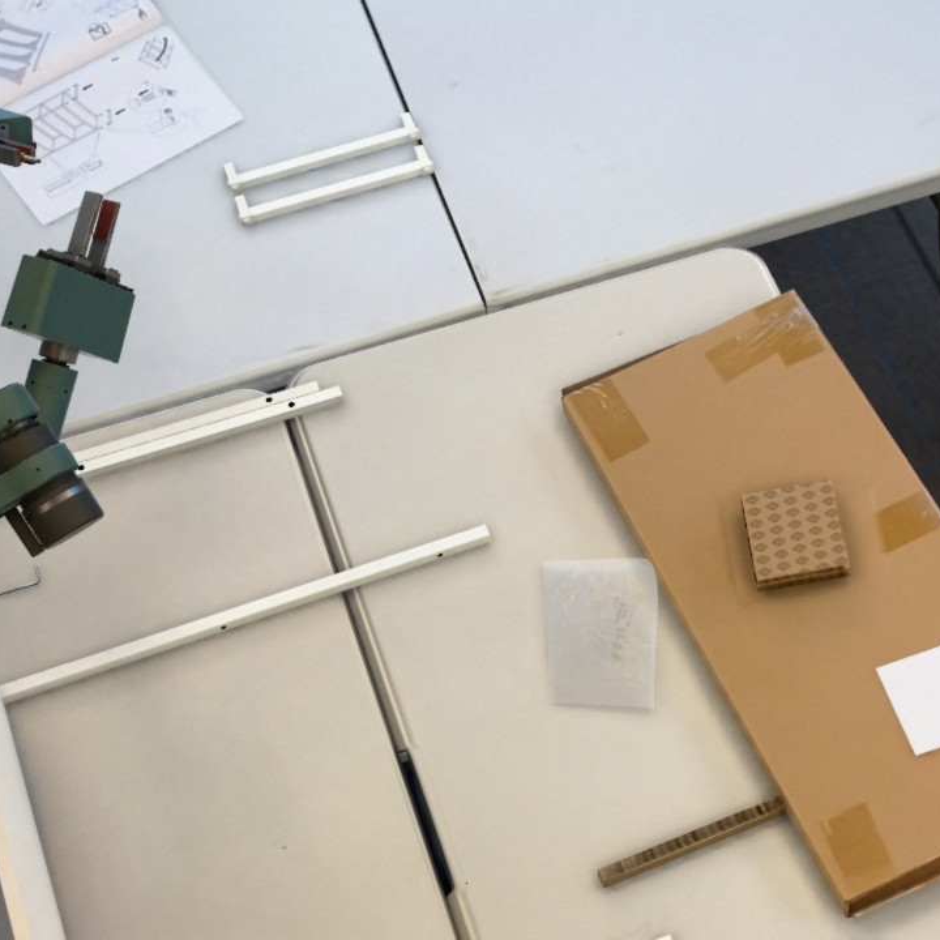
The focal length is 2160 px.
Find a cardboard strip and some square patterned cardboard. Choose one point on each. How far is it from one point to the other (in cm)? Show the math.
Cardboard strip: pixel (691, 844), depth ≈ 218.3 cm
Square patterned cardboard: pixel (810, 533), depth ≈ 230.1 cm
Gap across the image ≈ 33.7 cm
Depth gap = 230.1 - 218.3 = 11.8 cm
Total distance = √(gap across the image² + depth gap²) = √(33.7² + 11.8²) = 35.7 cm
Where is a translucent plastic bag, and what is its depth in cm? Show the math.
Position in the image: (594, 650)
Opposite edges: (547, 633), (656, 633)
Apparent span = 656 - 547 = 109 px
Physical span ≈ 11.9 cm
Distance from the camera = focal length · physical span / apparent span = 2160 · 11.9 / 109 = 235.8 cm
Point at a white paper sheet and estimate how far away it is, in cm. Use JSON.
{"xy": [939, 680], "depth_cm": 223.0}
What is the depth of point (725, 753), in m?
2.258
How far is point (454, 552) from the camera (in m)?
2.398
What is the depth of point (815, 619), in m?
2.286
